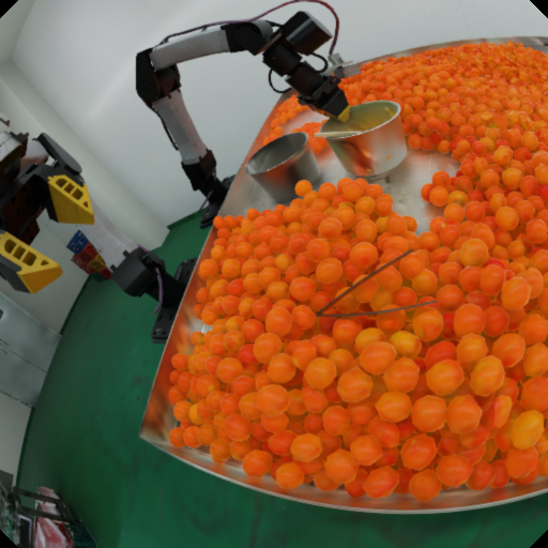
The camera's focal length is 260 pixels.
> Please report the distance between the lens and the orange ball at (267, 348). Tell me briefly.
25.5 centimeters, roughly.
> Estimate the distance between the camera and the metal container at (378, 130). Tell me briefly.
I'd say 33.0 centimeters.
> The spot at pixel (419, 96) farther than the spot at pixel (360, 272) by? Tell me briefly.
by 12.4 centimeters
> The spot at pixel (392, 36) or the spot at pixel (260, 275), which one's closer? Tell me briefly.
The spot at pixel (260, 275) sits closer.
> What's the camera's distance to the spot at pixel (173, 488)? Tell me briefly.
105.9 centimeters from the camera.
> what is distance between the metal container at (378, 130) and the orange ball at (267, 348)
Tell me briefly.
Best guess: 34.8 centimeters.
